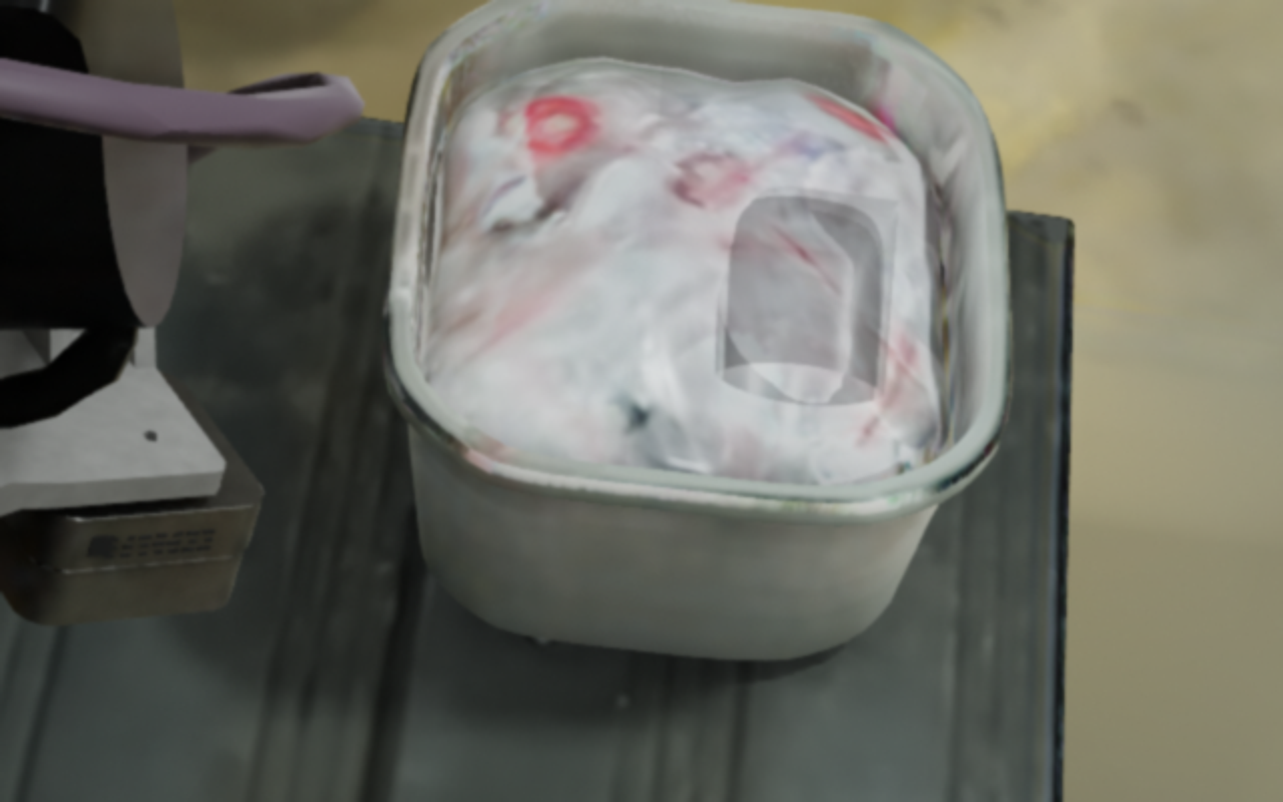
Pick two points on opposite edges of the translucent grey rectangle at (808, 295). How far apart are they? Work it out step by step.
Actual size ≈ 3.9 cm
Endpoints: (719, 289), (891, 302)
Size in pixels = √((891 − 719)² + (302 − 289)²) = 172 px
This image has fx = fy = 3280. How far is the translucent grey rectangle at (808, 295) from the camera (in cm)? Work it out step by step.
Distance from the camera = focal length × actual size / size in pixels = 3280 × 3.9 / 172 = 74.4 cm
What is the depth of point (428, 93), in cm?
76.9
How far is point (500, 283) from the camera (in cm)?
74.6
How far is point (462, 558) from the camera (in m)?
0.761
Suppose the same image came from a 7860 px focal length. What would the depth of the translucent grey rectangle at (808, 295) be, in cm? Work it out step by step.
Distance from the camera = focal length × actual size / size in pixels = 7860 × 3.9 / 172 = 178.2 cm
